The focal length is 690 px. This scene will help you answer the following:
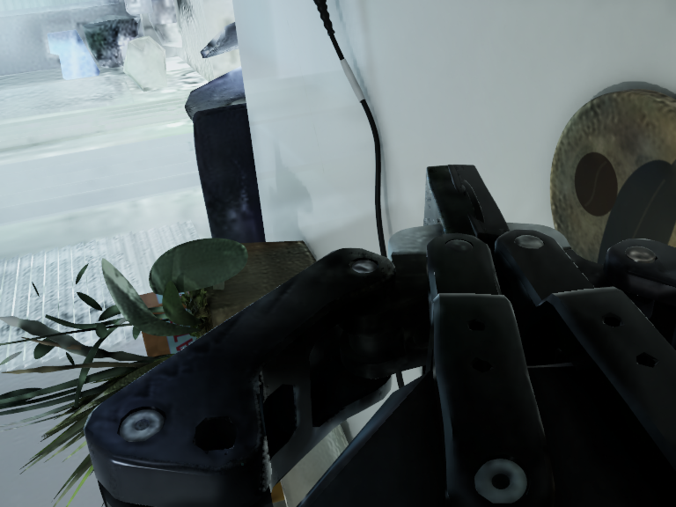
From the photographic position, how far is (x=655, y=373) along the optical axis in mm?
88

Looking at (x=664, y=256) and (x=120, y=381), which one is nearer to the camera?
(x=664, y=256)

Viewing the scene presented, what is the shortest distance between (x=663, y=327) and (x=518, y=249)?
33mm

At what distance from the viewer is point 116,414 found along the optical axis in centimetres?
8.9

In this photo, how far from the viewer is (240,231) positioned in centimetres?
132.9

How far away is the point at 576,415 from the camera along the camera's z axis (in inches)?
3.53

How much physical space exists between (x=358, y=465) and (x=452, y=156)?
1.222 feet

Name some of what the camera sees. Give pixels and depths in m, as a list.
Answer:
- black cable [345,65]: 0.552 m
- potted green plant [223,277]: 0.694 m

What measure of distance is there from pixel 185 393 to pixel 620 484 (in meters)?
0.055

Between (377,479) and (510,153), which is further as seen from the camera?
(510,153)

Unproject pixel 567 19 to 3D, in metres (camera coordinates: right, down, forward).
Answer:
(0.103, -0.105, 0.308)

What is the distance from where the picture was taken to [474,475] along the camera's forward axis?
7.4 cm

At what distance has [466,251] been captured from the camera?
0.402 feet

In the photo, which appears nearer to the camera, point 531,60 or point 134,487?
point 134,487

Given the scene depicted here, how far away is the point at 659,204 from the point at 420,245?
170 millimetres

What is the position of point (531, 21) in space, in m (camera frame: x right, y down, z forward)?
(0.094, -0.112, 0.333)

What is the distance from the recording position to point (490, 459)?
2.98 inches

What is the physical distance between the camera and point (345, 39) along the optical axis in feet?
1.873
